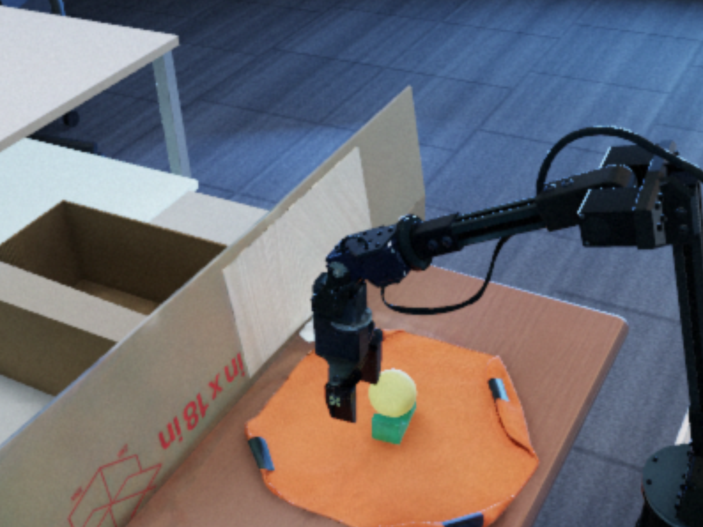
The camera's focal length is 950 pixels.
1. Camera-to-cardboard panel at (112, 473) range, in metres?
0.903 metres
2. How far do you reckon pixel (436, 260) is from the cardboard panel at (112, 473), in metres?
1.686 metres
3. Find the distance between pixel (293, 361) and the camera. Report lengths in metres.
1.120 metres
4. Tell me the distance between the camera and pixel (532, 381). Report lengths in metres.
1.077 metres
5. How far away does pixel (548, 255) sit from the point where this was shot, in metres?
2.514 metres
